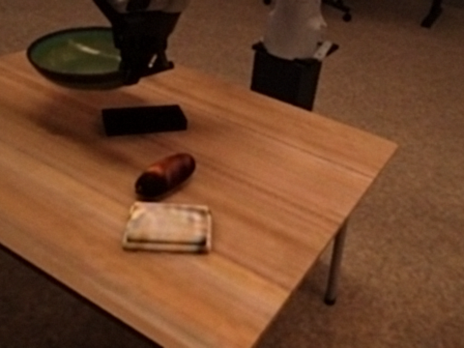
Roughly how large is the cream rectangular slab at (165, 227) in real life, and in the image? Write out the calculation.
Actual size ≈ 10.5 cm
Edge pixels: (126, 226), (210, 229)
Size in pixels = √((210 − 126)² + (229 − 226)²) = 84 px
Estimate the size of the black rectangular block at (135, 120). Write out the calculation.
Actual size ≈ 13.8 cm
Edge pixels: (103, 122), (185, 117)
Size in pixels = √((185 − 103)² + (122 − 117)²) = 82 px
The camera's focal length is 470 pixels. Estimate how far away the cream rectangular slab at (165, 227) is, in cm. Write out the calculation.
Depth = focal length × actual size ÷ size in pixels = 470 × 10.5 ÷ 84 = 58.8 cm
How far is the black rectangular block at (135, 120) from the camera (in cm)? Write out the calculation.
Depth = focal length × actual size ÷ size in pixels = 470 × 13.8 ÷ 82 = 79.1 cm
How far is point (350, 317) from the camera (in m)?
1.12
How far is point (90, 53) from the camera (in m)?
0.84
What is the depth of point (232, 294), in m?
0.54
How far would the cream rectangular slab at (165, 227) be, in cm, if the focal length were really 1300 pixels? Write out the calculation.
Depth = focal length × actual size ÷ size in pixels = 1300 × 10.5 ÷ 84 = 162.5 cm
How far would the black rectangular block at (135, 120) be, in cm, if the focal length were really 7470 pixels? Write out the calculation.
Depth = focal length × actual size ÷ size in pixels = 7470 × 13.8 ÷ 82 = 1257.1 cm
